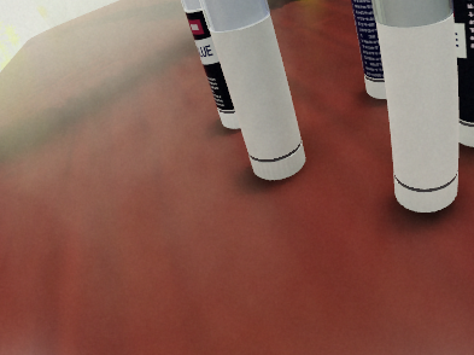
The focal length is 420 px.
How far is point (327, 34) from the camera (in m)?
0.325
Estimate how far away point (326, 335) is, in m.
0.109
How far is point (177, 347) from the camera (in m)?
0.121
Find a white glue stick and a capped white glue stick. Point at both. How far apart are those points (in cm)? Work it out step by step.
White glue stick: pixel (255, 52), depth ~ 15.6 cm
Capped white glue stick: pixel (410, 73), depth ~ 11.4 cm
Difference in the image plane ~ 4.3 cm
Depth difference = 15.6 - 11.4 = 4.2 cm
Total distance = sqrt(difference in the image plane**2 + depth difference**2) = sqrt(4.3**2 + 4.2**2) = 6.0 cm
